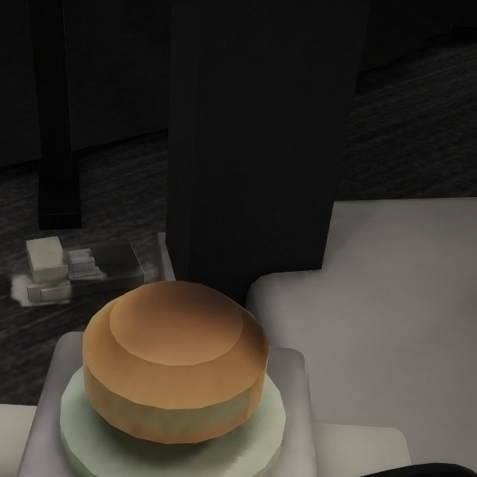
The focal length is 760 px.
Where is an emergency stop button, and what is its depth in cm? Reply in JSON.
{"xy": [172, 396], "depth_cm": 14.7}
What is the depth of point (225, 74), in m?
0.637
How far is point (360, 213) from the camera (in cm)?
87.1
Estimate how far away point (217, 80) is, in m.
0.639
